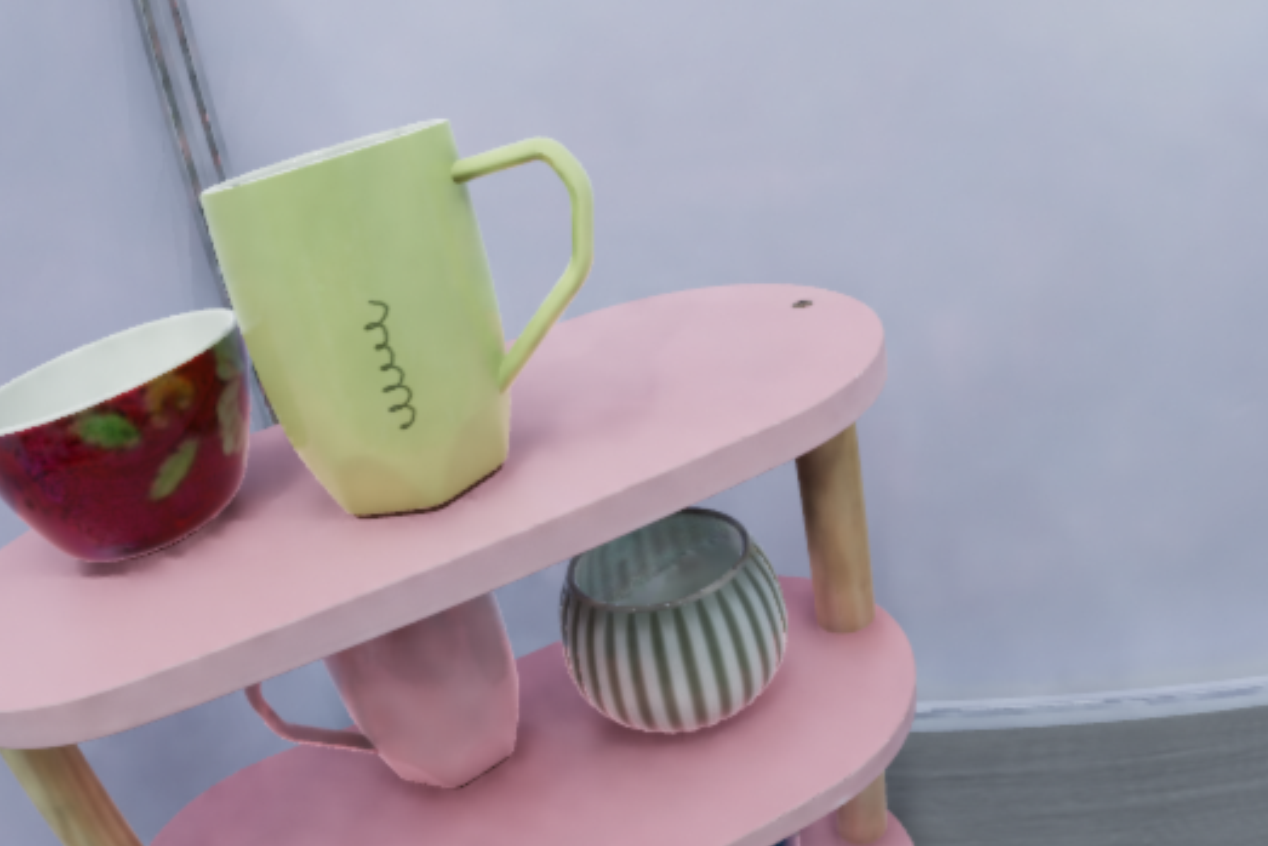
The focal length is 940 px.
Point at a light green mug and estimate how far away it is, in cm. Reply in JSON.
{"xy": [306, 265], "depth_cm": 25.1}
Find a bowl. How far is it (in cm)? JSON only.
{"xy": [54, 437], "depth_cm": 26.3}
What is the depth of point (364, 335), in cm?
25.9
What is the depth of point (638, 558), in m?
0.458
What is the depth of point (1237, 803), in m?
0.437
